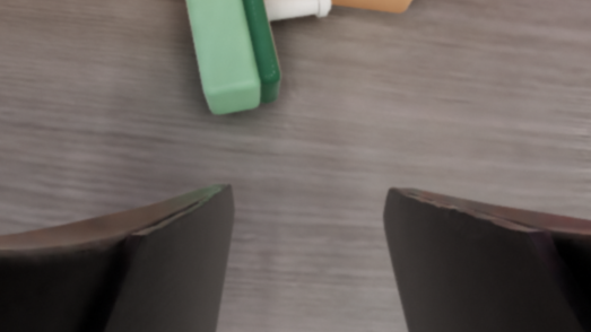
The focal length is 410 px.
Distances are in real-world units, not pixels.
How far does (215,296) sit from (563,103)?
0.599 feet

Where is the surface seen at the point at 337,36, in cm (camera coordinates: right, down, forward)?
(1.9, -5.8, 18.4)

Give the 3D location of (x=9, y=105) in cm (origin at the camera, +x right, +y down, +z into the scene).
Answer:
(-11.4, -2.4, 16.5)

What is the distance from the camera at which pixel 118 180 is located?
0.537 ft

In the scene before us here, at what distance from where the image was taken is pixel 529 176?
7.09 inches

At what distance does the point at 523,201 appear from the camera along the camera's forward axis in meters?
0.18

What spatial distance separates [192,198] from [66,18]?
0.14 meters

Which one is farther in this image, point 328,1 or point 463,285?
point 328,1

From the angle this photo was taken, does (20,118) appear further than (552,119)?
No

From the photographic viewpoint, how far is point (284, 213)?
0.17m

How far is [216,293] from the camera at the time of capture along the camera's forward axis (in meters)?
0.09

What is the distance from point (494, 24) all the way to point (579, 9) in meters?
0.05

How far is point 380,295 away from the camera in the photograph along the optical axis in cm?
16.5

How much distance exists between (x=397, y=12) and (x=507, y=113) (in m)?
0.07

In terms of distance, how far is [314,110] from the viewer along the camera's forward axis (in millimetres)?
176

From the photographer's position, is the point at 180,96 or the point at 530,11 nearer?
the point at 180,96

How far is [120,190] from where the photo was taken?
16.3 centimetres

